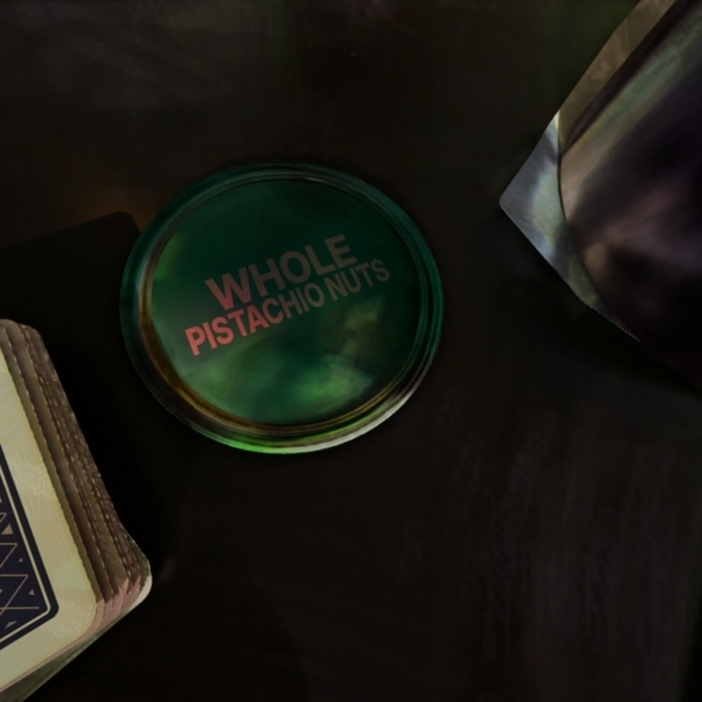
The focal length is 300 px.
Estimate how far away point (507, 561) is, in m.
0.078
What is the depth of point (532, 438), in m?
0.087
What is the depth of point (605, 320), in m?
0.101
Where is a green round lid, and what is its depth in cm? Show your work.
Position in the image: (273, 312)
Edges: (139, 235), (423, 377)
Size in pixels = √((423 - 139)² + (377 - 235)²) = 318 px
Actual size ≈ 8.7 cm
Depth = focal length · actual size / size in pixels = 300 · 8.7 / 318 = 8.2 cm
